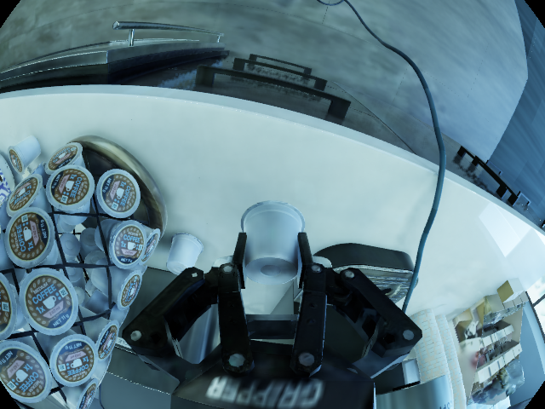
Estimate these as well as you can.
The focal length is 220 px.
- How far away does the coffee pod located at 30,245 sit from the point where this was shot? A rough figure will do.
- 9cm
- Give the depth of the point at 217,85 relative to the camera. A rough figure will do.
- 28cm
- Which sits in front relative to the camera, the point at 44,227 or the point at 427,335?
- the point at 44,227
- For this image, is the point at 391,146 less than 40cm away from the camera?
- yep
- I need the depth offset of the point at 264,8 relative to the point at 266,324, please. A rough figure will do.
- 59cm
